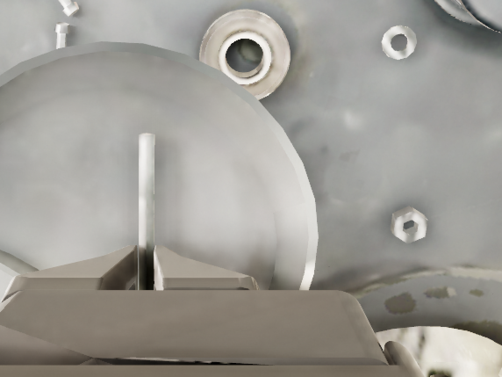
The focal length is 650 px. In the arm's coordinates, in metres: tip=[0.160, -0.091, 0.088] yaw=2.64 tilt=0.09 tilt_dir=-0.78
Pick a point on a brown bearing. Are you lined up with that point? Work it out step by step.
Brown bearing: pixel (238, 20)
Going straight down, the gripper lands at: (152, 242)
Offset right in the picture ≈ 0.027 m
Offset up in the picture ≈ 0.069 m
Picture right, in the arm's axes = (cos(yaw), sin(yaw)) = (cos(2.64), sin(2.64)) = (-0.877, 0.481)
Picture up, in the arm's axes = (-sin(yaw), cos(yaw)) = (-0.481, -0.877)
Move = offset right × picture right + offset up × picture up = 0.027 × (-0.877, 0.481) + 0.069 × (-0.481, -0.877) = (-0.057, -0.048) m
Goal = tip + move = (0.160, -0.091) + (-0.057, -0.048) = (0.103, -0.139) m
Distance to move = √((-0.057)² + (-0.048)²) = 0.075 m
Lined up (within 0.02 m)? 0.075 ≥ 0.02, so no
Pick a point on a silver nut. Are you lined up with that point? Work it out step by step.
Silver nut: pixel (409, 215)
Going straight down, the gripper lands at: (152, 242)
Offset right in the picture ≈ 0.101 m
Offset up in the picture ≈ -0.010 m, after correcting for the viewing angle (in raw pixels, the point is above the landing spot)
Picture right, in the arm's axes = (cos(yaw), sin(yaw)) = (cos(2.64), sin(2.64)) = (-0.877, 0.481)
Picture up, in the arm's axes = (-sin(yaw), cos(yaw)) = (-0.481, -0.877)
Move = offset right × picture right + offset up × picture up = 0.101 × (-0.877, 0.481) + (-0.010) × (-0.481, -0.877) = (-0.084, 0.057) m
Goal = tip + move = (0.160, -0.091) + (-0.084, 0.057) = (0.076, -0.034) m
Distance to move = √((-0.084)² + 0.057²) = 0.102 m
Lined up (within 0.02 m)? 0.102 ≥ 0.02, so no
